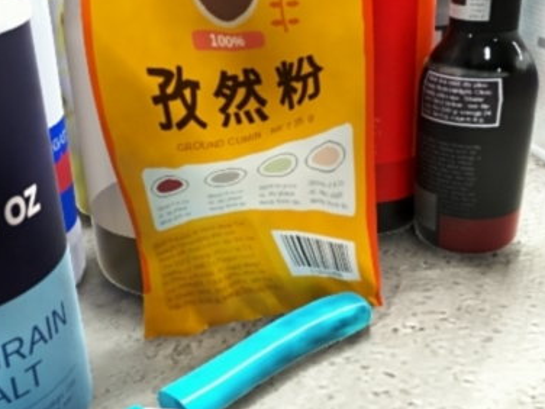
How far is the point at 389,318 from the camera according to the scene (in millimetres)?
298

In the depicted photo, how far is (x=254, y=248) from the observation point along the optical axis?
0.281 metres

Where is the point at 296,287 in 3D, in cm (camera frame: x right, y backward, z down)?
(1.0, -29.6, 3.4)

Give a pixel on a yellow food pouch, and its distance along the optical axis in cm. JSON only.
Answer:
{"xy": [209, 144], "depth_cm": 26.2}

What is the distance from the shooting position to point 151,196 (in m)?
0.265

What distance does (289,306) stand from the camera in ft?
0.990

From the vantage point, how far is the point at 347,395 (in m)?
0.255

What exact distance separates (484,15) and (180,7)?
0.129 metres

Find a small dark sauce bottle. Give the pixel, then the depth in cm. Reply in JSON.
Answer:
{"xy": [481, 34], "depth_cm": 30.6}

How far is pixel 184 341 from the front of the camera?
0.288 meters

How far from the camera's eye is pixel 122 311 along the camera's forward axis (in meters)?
0.310

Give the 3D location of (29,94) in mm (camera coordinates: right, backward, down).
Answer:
(-69, -203, -31)

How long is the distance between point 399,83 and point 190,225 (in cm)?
12.3

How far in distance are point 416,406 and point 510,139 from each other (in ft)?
0.426

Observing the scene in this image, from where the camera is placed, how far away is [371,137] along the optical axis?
0.304m

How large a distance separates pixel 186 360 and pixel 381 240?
0.424 feet
